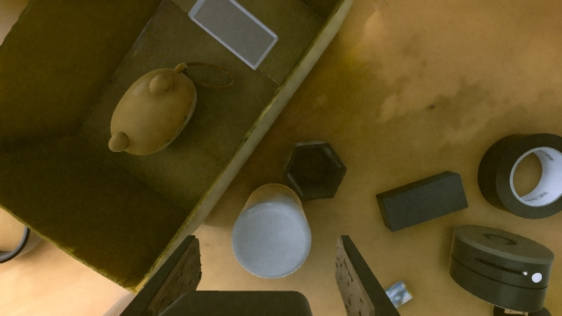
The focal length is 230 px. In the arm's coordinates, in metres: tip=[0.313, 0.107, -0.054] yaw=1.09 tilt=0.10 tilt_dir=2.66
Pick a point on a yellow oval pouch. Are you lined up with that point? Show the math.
Yellow oval pouch: at (140, 131)
Where the gripper would land: (270, 239)
Gap right in the picture ≈ -0.082 m
Gap up in the picture ≈ 0.068 m
Picture right, in the arm's axes = (cos(yaw), sin(yaw)) = (cos(1.09), sin(1.09)) = (0.462, 0.887)
Picture up, in the arm's axes = (-sin(yaw), cos(yaw)) = (-0.887, 0.462)
Move = gap right * picture right + gap up * picture up = -0.082 * (0.462, 0.887) + 0.068 * (-0.887, 0.462) = (-0.098, -0.041) m
Goal = tip + move = (0.313, 0.107) + (-0.098, -0.041) = (0.215, 0.066) m
Length of the move = sqrt((-0.098)^2 + (-0.041)^2) = 0.106 m
Lined up (within 0.02 m)? 0.106 >= 0.02, so no
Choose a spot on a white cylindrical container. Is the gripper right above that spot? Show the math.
White cylindrical container: at (268, 249)
Where the gripper would land: (270, 239)
Gap right in the picture ≈ -0.001 m
Gap up in the picture ≈ -0.007 m
Picture right, in the arm's axes = (cos(yaw), sin(yaw)) = (cos(1.09), sin(1.09)) = (0.462, 0.887)
Picture up, in the arm's axes = (-sin(yaw), cos(yaw)) = (-0.887, 0.462)
Move = gap right * picture right + gap up * picture up = -0.001 * (0.462, 0.887) + (-0.007) * (-0.887, 0.462) = (0.006, -0.004) m
Goal = tip + move = (0.313, 0.107) + (0.006, -0.004) = (0.319, 0.103) m
Length of the move = sqrt(0.006^2 + (-0.004)^2) = 0.007 m
Lined up (within 0.02 m)? 0.007 < 0.02, so yes
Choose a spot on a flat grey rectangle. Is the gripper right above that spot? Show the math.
Flat grey rectangle: at (248, 40)
Where the gripper would land: (270, 239)
Gap right in the picture ≈ -0.019 m
Gap up in the picture ≈ 0.138 m
Picture right, in the arm's axes = (cos(yaw), sin(yaw)) = (cos(1.09), sin(1.09)) = (0.462, 0.887)
Picture up, in the arm's axes = (-sin(yaw), cos(yaw)) = (-0.887, 0.462)
Move = gap right * picture right + gap up * picture up = -0.019 * (0.462, 0.887) + 0.138 * (-0.887, 0.462) = (-0.131, 0.047) m
Goal = tip + move = (0.313, 0.107) + (-0.131, 0.047) = (0.182, 0.154) m
Length of the move = sqrt((-0.131)^2 + 0.047^2) = 0.139 m
Lined up (within 0.02 m)? 0.139 >= 0.02, so no
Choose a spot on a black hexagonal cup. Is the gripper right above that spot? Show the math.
Black hexagonal cup: at (309, 175)
Where the gripper would land: (270, 239)
Gap right in the picture ≈ 0.031 m
Gap up in the picture ≈ 0.032 m
Picture right, in the arm's axes = (cos(yaw), sin(yaw)) = (cos(1.09), sin(1.09)) = (0.462, 0.887)
Picture up, in the arm's axes = (-sin(yaw), cos(yaw)) = (-0.887, 0.462)
Move = gap right * picture right + gap up * picture up = 0.031 * (0.462, 0.887) + 0.032 * (-0.887, 0.462) = (-0.014, 0.042) m
Goal = tip + move = (0.313, 0.107) + (-0.014, 0.042) = (0.299, 0.149) m
Length of the move = sqrt((-0.014)^2 + 0.042^2) = 0.044 m
Lined up (within 0.02 m)? 0.044 >= 0.02, so no
